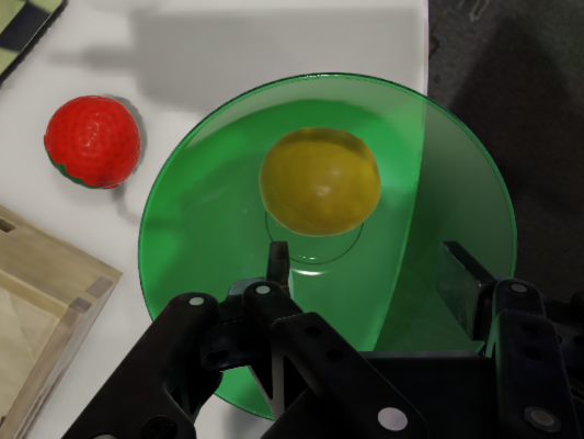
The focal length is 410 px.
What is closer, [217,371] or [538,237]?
[217,371]

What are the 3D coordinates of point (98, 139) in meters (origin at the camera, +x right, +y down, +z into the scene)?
(-0.093, -0.038, 0.195)

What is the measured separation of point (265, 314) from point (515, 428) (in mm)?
59

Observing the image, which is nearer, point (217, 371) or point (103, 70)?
point (217, 371)

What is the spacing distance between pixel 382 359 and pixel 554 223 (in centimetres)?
113.5

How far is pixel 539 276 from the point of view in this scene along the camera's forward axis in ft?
3.51

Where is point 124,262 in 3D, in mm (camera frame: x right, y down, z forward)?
(-104, 27, 253)

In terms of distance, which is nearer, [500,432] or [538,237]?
[500,432]

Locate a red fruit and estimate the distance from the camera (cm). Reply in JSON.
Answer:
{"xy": [101, 130], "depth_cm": 19.5}

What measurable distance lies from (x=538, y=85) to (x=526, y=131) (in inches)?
4.09

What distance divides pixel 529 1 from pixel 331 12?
0.92m

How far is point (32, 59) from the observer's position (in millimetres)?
221

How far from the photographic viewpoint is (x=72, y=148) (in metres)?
0.19

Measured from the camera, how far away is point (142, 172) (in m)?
0.24

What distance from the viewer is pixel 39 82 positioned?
224 mm

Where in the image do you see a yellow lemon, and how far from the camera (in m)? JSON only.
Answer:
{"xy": [310, 195], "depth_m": 0.184}

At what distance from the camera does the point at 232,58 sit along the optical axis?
22.2cm

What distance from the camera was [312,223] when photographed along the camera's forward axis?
192 millimetres

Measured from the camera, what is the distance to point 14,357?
0.26 m
